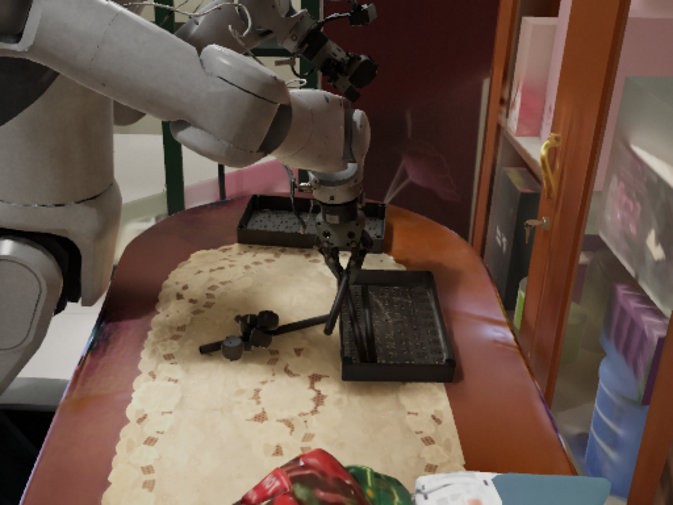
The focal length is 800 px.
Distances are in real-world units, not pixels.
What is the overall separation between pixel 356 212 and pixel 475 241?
444 millimetres

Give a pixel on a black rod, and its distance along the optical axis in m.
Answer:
(333,314), 1.196 m

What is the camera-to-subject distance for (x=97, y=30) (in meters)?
0.808

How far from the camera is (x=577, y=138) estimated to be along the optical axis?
1.069m

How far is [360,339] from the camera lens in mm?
1234

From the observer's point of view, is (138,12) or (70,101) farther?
(138,12)

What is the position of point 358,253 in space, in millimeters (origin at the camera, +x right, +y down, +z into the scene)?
(34, 1, 1250)

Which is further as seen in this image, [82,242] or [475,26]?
[475,26]

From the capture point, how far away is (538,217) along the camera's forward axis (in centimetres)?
122.6

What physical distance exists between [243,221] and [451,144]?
92.6 cm

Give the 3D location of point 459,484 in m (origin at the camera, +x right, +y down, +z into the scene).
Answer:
(0.136, 0.257, 0.888)

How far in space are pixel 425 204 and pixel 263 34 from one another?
40.82 inches

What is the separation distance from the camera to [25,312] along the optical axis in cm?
118.2

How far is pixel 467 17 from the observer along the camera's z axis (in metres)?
2.156

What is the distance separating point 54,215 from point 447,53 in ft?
4.485

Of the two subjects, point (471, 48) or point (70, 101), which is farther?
point (471, 48)

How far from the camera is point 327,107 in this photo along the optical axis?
103.8 cm

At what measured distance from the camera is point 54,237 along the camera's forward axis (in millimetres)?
1166
